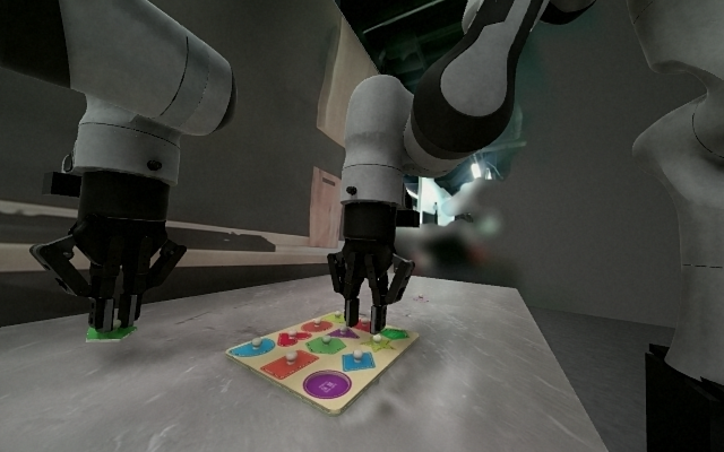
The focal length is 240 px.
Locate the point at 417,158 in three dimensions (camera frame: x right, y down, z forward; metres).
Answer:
(0.073, -0.088, 0.315)

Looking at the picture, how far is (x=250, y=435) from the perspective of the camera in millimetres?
183

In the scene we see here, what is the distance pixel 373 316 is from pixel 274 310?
0.27 metres

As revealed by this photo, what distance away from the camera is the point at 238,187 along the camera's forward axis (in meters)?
0.67

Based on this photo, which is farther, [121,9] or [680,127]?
[680,127]

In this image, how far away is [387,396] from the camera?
23.9 cm

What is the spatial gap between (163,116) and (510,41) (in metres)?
0.35

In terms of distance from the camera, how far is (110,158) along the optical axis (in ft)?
0.81

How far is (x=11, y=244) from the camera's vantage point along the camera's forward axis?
1.172ft

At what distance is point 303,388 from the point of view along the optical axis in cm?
23.4

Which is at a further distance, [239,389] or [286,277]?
[286,277]

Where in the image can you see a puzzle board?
[326, 389]

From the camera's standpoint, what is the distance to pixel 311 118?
915mm

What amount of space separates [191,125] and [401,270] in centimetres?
28.4

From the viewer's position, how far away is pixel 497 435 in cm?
19.6

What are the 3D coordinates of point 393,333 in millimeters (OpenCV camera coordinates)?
(51, 177, 394)

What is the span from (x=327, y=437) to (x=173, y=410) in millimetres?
135

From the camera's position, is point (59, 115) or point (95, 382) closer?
point (95, 382)
